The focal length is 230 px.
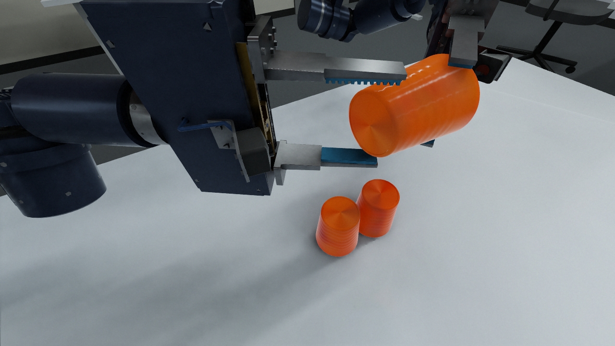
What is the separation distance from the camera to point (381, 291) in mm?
320

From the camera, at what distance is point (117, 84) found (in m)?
0.163

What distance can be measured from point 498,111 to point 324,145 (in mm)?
456

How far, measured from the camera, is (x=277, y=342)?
0.940 feet

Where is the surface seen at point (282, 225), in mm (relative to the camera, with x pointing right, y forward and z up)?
(-43, 389, -90)

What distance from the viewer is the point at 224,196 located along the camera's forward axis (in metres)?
0.432

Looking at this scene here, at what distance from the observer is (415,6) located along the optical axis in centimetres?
41.6

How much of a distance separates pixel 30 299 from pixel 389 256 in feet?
1.728

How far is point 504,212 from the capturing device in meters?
0.393

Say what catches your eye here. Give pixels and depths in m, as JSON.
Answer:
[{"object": "orange cup", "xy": [411, 123], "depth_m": 0.156}]

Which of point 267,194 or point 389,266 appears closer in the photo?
point 267,194

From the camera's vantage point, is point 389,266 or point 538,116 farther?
point 538,116

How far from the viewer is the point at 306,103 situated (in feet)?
2.030

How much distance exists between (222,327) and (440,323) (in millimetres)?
284

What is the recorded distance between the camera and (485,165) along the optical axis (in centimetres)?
46.1

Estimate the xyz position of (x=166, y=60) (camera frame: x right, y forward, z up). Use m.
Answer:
(-0.080, 0.130, 0.064)

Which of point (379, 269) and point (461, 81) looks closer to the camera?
point (461, 81)

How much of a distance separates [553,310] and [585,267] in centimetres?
9.7
